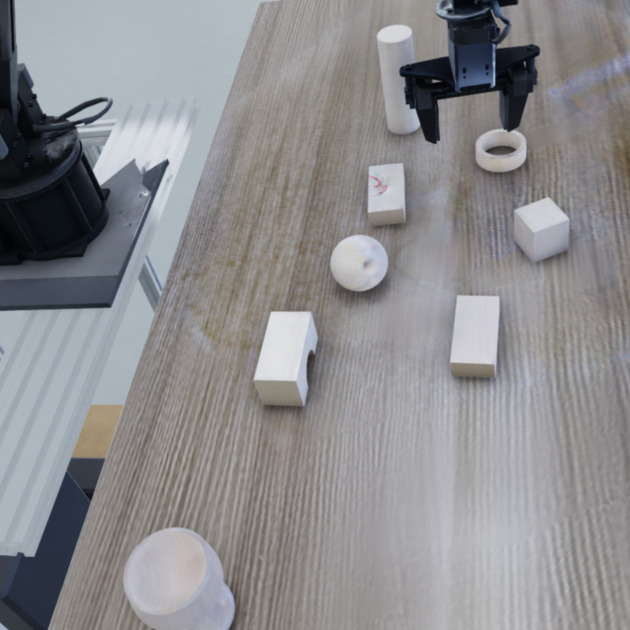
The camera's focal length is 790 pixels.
Which of these is closer to the viewer: the goblet seen at column 190, row 615 or the wooden ball seen at column 352, row 255?
A) the wooden ball B) the goblet
-> B
Which of these is closer to the viewer: the arch seen at column 282, row 332 or the ring seen at column 517, row 142?
A) the ring B) the arch
-> B
Which of these is closer to the viewer: the flat wooden block seen at column 465, row 344 or pixel column 60, row 254?
A) pixel column 60, row 254 B) the flat wooden block seen at column 465, row 344
-> B
Which of these is closer to the viewer: pixel column 555, row 316 or pixel column 320, row 176?
A) pixel column 320, row 176 B) pixel column 555, row 316
-> B
